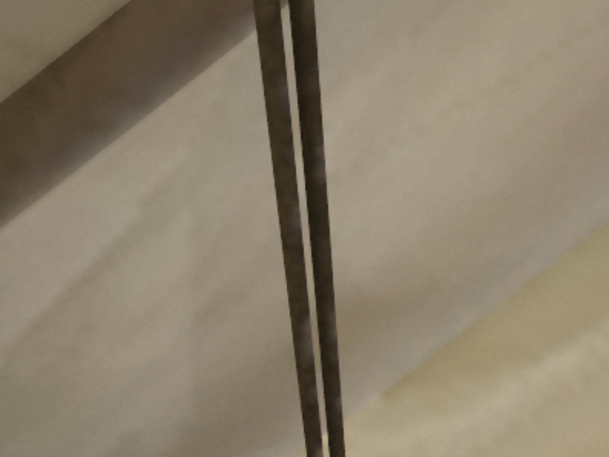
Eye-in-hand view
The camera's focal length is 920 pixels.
From where the camera stands, is the surface at (91, 118) or the surface at (451, 356) closer? The surface at (91, 118).
Is the separation between the surface at (292, 9) and the camera under 10 centimetres? Yes.
Work out how far the surface at (102, 123) is from the camera's viewpoint. A rough figure will do. Approximately 18 centimetres.
Say the depth of the surface at (353, 144). A rough figure will do. Approximately 22 centimetres.
Quick check: how far is the surface at (434, 120) from the surface at (451, 356)? A rough figure will do. Approximately 16 centimetres.
Give me the depth of the surface at (434, 120). A rough figure will do. Approximately 23 centimetres.
